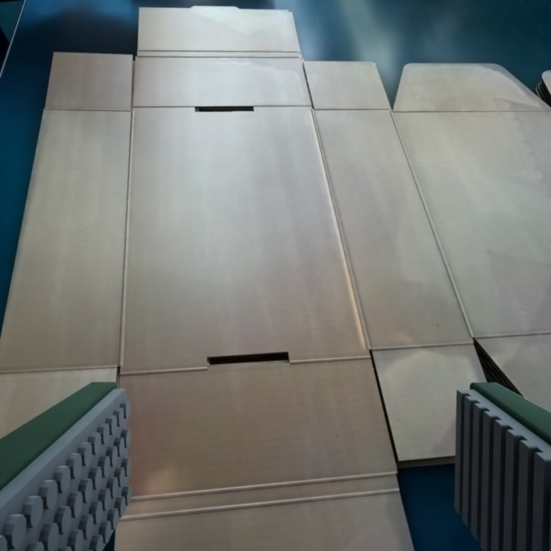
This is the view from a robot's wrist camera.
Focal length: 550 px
estimated depth of the surface at <114, 527> = 8.8 centimetres
farther object (the surface at <335, 431> | the surface at <201, 69>) = the surface at <201, 69>
the surface at <178, 462>–the surface at <456, 434> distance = 14.5 centimetres
measured distance the surface at <548, 105> to the surface at <481, 442> = 35.2 centimetres
camera range to the surface at <456, 434> = 9.8 centimetres
farther one between the surface at <548, 105> and the surface at <481, 442> = the surface at <548, 105>
estimated depth of the surface at <178, 462> = 21.6 centimetres
